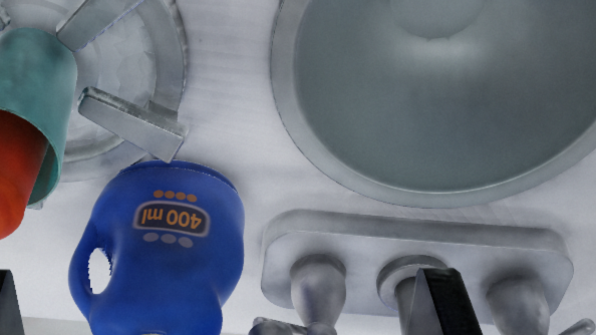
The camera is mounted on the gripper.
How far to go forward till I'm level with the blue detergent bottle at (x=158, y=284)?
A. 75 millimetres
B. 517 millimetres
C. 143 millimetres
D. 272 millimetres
C
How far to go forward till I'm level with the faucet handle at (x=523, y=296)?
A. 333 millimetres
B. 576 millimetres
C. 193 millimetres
C
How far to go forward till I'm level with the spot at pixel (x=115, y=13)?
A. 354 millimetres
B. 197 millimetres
B
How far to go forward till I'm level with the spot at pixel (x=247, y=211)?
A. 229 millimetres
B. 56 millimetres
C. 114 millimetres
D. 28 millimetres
A
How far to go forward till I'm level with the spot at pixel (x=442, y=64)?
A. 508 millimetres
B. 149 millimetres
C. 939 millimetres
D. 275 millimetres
D
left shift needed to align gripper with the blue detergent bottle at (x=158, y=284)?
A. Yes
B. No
A
